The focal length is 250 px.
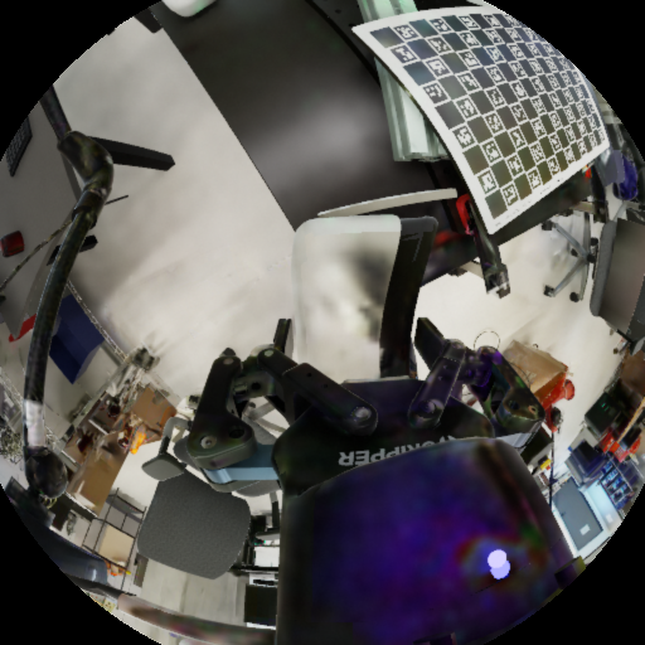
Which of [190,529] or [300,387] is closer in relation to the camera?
[300,387]

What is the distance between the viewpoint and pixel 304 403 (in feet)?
0.343

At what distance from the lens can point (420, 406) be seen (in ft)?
0.256

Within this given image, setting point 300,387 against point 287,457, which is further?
point 300,387

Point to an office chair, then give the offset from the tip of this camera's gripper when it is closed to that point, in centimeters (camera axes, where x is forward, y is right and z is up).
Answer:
[178, 523], offset (45.3, -58.6, -78.8)

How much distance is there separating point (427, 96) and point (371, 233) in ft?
0.398

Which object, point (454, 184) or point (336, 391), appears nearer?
point (336, 391)

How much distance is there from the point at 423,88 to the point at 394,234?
0.122m

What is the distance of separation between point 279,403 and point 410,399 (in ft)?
0.205

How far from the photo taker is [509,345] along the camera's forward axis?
1.194m

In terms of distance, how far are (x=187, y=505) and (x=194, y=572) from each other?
0.339 metres

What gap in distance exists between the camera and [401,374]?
169 millimetres

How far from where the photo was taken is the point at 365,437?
0.245 ft

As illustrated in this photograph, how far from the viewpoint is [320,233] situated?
0.473 feet

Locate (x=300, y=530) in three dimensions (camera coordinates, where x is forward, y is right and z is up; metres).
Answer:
(0.039, -0.005, -0.043)

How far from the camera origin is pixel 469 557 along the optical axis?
0.066ft

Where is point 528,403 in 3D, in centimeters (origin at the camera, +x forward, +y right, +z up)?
(7.6, 8.7, -3.4)

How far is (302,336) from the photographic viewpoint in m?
0.167
